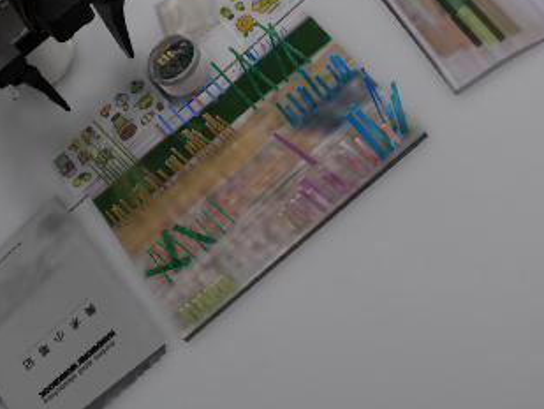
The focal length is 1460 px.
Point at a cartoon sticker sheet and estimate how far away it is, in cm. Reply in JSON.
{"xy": [247, 4], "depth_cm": 160.2}
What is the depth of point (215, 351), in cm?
139.5
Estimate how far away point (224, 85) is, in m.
1.549
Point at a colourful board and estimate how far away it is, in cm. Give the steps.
Position in the image: (183, 212)
Edges: (120, 244), (369, 77)
Span in the image = √((369 - 120)² + (244 - 77)²) = 300 px
Physical span ≈ 30.6 cm
Distance = focal length × physical span / span in the image = 1460 × 30.6 / 300 = 148.9 cm
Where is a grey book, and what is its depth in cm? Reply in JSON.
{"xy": [43, 325], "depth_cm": 150.4}
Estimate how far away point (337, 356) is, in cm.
132.6
